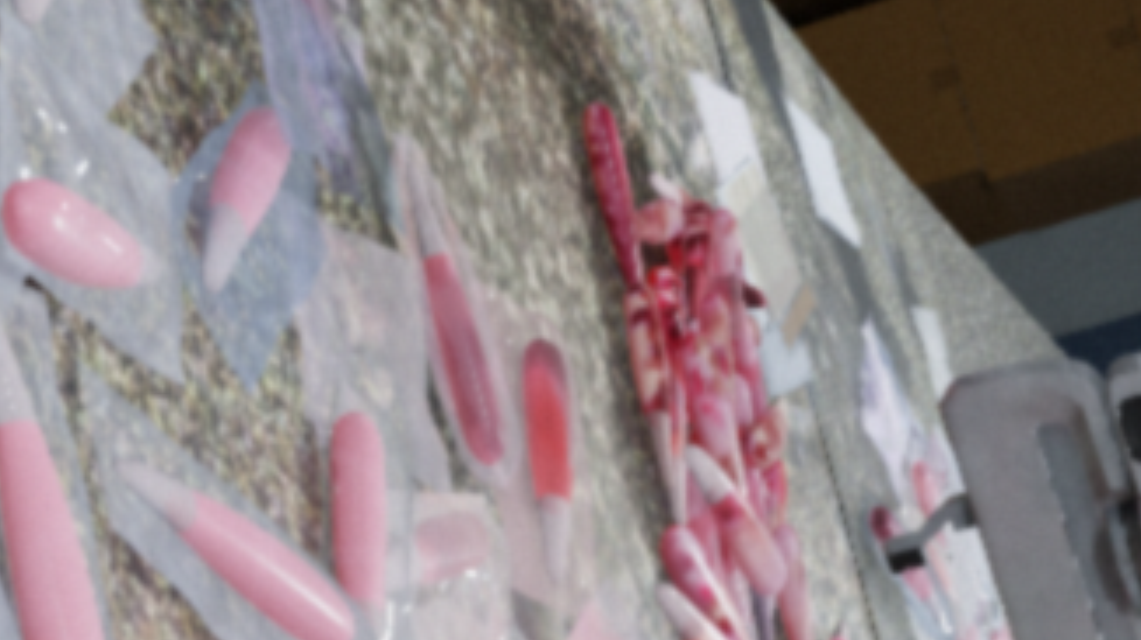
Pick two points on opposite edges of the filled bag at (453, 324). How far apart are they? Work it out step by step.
True size ≈ 11.6 cm
Opposite edges: (400, 133), (501, 492)
Size in pixels = √((501 − 400)² + (492 − 133)²) = 373 px
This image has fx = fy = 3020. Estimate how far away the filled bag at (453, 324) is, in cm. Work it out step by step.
Distance from the camera = focal length × true size ÷ size in pixels = 3020 × 11.6 ÷ 373 = 93.9 cm
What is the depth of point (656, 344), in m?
1.237
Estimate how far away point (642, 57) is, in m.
1.461
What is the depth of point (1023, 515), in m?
1.392
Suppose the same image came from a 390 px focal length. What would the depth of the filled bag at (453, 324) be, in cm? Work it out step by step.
Distance from the camera = focal length × true size ÷ size in pixels = 390 × 11.6 ÷ 373 = 12.1 cm
